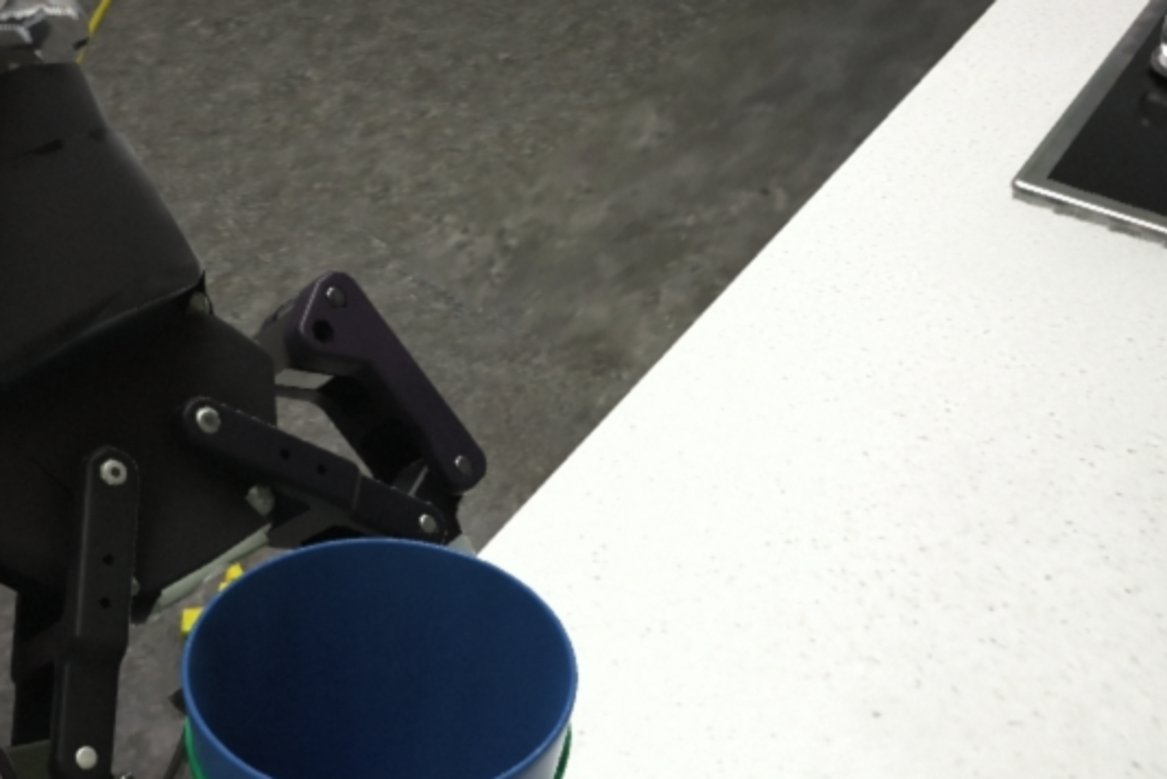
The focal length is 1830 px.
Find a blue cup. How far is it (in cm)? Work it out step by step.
Location: (450, 666)
Opposite edges: (183, 700), (575, 700)
Size in pixels = 575 − 183 = 392 px
Physical size ≈ 7.8 cm
Distance from the camera = focal length × physical size / size in pixels = 1830 × 7.8 / 392 = 36.4 cm
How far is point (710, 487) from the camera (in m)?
0.58
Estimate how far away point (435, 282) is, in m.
2.32
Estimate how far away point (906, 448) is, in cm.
60.3
